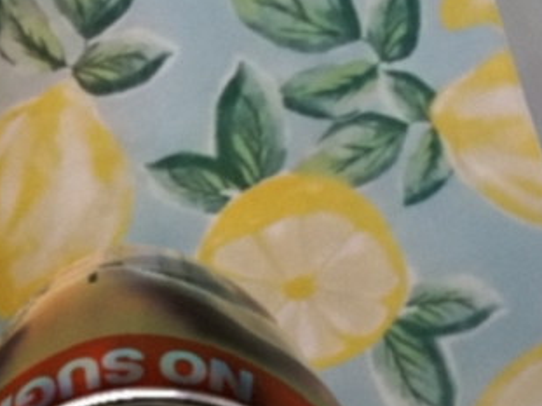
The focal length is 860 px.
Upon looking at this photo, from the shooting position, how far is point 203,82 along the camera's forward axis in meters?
0.33

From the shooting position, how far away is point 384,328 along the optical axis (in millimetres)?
333

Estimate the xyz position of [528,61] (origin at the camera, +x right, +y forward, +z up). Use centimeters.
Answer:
(30.1, 113.8, 16.4)

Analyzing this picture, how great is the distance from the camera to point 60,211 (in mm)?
323

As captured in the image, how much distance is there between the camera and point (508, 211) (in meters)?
0.34

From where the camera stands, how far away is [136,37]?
0.33 metres

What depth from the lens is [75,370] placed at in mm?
99

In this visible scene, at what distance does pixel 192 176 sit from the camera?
33.0 cm

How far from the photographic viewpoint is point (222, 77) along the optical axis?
0.33m

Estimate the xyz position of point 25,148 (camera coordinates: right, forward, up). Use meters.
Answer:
(-0.094, 0.324, 0.021)

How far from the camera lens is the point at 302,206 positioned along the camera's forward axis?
333 mm

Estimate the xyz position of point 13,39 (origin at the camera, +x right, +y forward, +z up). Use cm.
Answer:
(-9.8, 32.7, 6.3)
